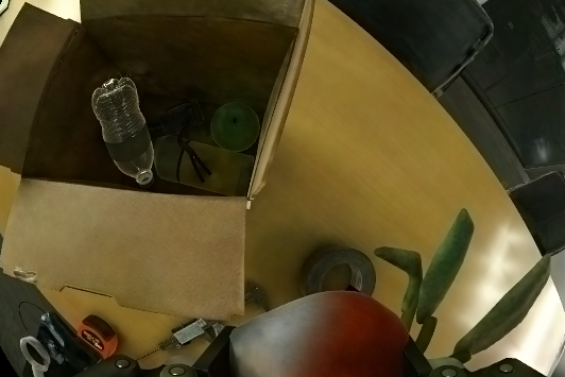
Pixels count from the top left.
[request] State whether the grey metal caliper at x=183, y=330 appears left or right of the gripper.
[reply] left
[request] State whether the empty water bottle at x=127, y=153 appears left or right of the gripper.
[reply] left
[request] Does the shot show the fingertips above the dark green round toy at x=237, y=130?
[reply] no
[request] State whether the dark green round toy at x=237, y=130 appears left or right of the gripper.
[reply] left
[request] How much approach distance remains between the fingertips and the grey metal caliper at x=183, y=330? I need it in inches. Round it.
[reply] 10 in
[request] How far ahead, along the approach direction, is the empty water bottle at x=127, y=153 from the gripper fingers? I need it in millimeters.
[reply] 136 mm
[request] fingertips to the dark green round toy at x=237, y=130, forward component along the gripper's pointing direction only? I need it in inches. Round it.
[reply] 8 in
